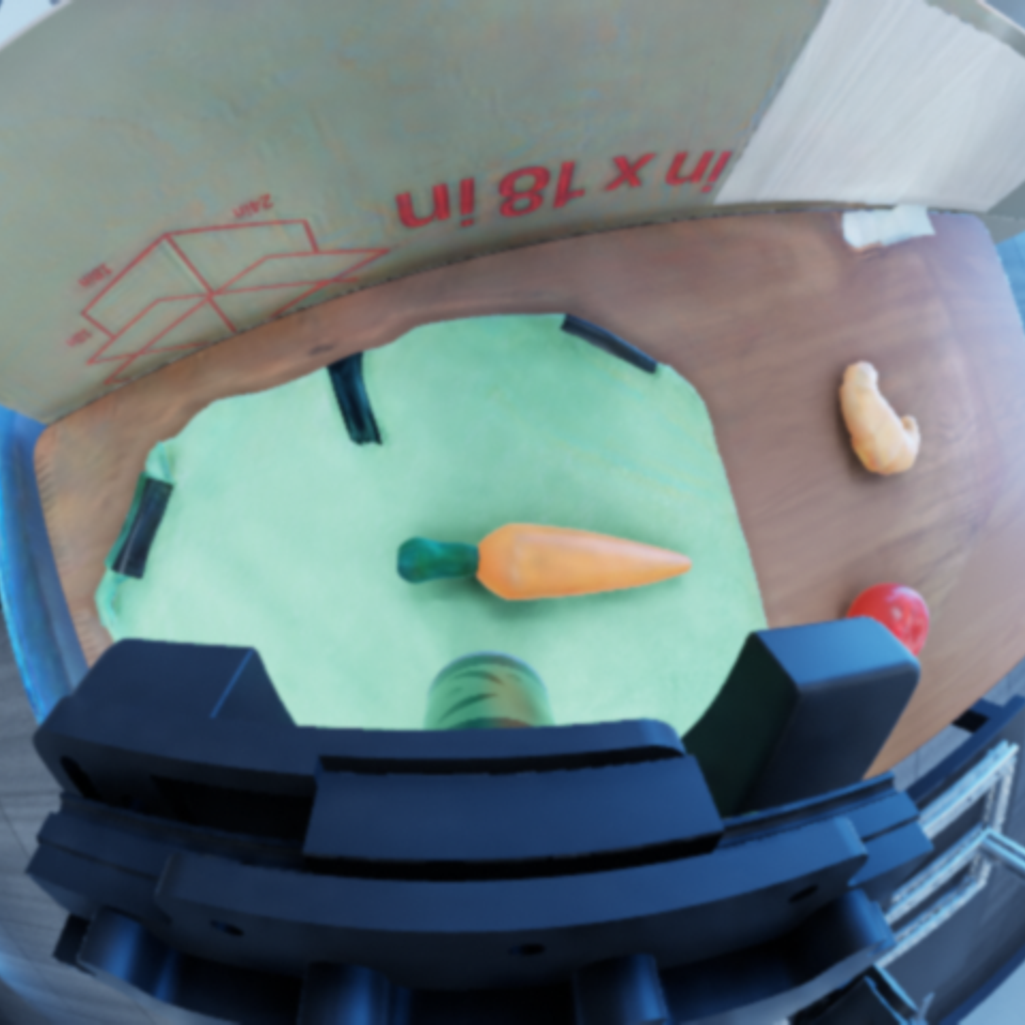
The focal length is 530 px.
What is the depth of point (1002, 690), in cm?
102.7
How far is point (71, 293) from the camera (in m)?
0.14
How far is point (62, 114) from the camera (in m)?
0.07
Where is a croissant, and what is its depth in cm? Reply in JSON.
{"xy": [863, 400], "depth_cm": 20.9}
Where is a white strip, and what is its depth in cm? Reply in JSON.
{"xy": [885, 223], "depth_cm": 22.6}
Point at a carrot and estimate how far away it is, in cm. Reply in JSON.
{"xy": [507, 564], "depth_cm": 18.6}
